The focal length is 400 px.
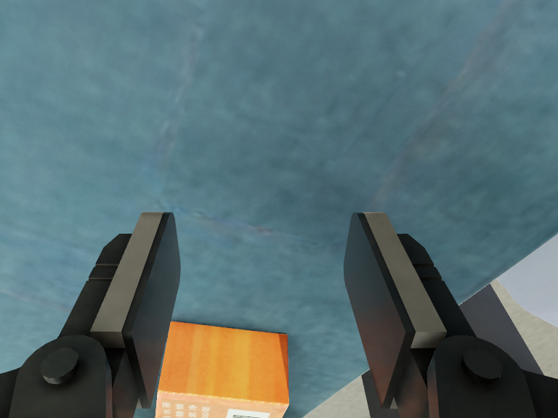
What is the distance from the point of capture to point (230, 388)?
26.7 cm

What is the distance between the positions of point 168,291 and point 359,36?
0.457 ft

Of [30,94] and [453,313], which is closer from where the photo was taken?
[453,313]

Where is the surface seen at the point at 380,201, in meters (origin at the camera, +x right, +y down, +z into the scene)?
(0.057, -0.004, 0.233)

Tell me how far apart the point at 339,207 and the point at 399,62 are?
8.5cm

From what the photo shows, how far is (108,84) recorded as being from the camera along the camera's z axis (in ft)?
0.597

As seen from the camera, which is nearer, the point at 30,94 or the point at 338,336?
the point at 30,94

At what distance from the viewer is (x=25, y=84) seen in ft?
0.588

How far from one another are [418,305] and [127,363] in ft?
0.165

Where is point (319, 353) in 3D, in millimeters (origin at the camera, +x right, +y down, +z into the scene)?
(32, 117, 330)

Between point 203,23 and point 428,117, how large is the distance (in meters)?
0.115

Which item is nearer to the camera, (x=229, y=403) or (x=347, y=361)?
(x=229, y=403)

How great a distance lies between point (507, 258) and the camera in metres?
0.268

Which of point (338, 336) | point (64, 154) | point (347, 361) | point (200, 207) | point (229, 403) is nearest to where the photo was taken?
point (64, 154)

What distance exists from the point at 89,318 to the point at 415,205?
0.202m

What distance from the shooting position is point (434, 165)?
0.220m

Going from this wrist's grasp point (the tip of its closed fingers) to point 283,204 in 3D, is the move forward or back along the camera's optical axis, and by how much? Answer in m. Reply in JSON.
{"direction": "forward", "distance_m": 0.134}

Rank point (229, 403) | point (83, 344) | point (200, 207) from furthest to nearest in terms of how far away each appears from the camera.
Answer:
point (229, 403), point (200, 207), point (83, 344)

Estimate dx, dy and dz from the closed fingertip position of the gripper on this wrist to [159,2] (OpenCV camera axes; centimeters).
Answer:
(-4.5, -9.5, 6.5)

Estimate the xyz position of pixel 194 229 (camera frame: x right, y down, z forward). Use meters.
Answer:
(-0.051, 0.012, 0.240)

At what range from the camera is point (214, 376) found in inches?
10.61

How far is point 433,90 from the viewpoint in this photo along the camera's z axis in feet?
0.634

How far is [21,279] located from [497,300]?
0.546 meters

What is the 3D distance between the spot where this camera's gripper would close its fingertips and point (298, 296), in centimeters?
19.4

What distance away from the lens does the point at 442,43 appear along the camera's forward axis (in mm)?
180

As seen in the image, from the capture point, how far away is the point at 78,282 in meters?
0.265

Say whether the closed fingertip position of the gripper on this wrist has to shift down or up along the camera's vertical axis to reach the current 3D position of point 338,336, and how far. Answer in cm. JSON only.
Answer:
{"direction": "down", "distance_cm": 8.7}
